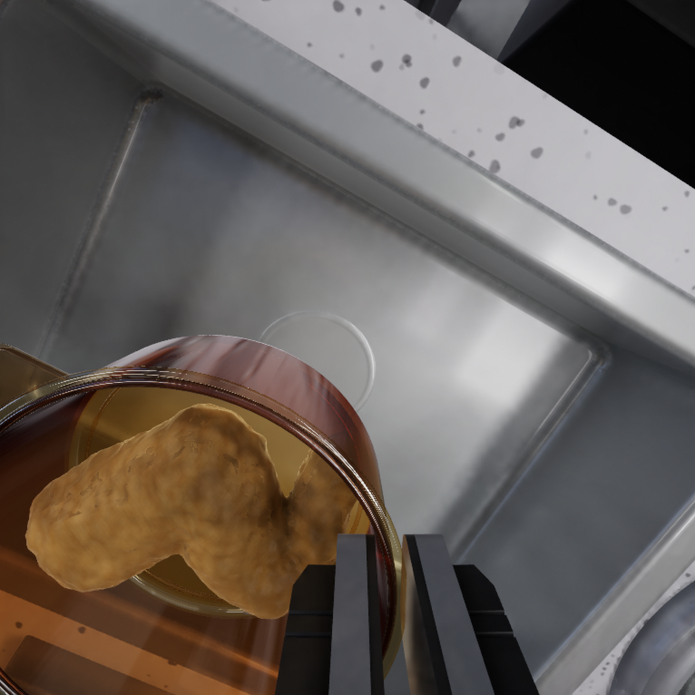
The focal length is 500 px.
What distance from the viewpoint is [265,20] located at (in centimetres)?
11.8

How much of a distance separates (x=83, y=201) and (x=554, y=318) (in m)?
0.190

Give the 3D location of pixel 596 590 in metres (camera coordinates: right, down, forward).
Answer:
(0.083, 0.081, 0.168)

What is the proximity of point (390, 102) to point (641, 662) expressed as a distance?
0.190 meters

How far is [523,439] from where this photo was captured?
22.4cm

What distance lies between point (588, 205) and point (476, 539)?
0.166 m

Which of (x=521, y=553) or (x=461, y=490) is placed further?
(x=461, y=490)

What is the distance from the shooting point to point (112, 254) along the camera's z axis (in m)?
0.203

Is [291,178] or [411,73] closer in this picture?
[411,73]

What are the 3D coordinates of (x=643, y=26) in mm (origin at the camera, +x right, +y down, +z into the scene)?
(145, -157, 246)

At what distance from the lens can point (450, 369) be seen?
0.706ft

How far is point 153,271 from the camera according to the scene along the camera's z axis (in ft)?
0.671

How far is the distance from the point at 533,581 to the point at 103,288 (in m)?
0.207

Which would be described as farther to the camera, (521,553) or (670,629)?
(521,553)

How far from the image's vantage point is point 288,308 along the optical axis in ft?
0.683

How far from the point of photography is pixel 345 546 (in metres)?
0.085

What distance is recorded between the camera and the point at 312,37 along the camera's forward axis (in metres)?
0.119

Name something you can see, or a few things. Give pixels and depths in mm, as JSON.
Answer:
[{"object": "brown chicken drumstick", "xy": [190, 479], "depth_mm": 98}]
